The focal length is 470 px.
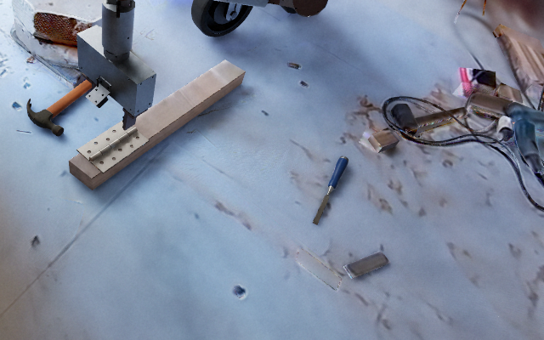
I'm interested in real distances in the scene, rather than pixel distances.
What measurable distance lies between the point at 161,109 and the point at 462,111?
0.907 meters

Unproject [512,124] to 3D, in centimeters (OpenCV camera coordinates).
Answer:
(73.8, -14.0, 145.2)

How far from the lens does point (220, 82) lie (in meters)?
1.186

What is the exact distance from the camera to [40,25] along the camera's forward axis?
40.56 inches

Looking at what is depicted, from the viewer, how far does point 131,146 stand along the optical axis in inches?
39.46

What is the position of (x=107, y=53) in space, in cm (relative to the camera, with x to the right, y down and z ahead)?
(-27.0, -19.0, 77.6)

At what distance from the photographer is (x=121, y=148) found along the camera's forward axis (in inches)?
38.97

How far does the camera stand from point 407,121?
1317 millimetres

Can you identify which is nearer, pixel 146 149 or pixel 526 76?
pixel 146 149

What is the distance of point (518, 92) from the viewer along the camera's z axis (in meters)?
1.581

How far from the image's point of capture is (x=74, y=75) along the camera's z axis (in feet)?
3.590

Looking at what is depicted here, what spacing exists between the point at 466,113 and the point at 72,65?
3.665 ft

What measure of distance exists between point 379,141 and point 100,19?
2.446 ft

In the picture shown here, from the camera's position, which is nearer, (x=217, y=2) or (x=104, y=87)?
(x=104, y=87)

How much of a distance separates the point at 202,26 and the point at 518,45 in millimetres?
1198

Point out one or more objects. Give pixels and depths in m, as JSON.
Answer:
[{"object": "blue handled chisel", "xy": [336, 174], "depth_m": 1.155}, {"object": "metal door hinge", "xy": [113, 146], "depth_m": 0.980}]

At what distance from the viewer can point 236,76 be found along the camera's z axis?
121.5 centimetres
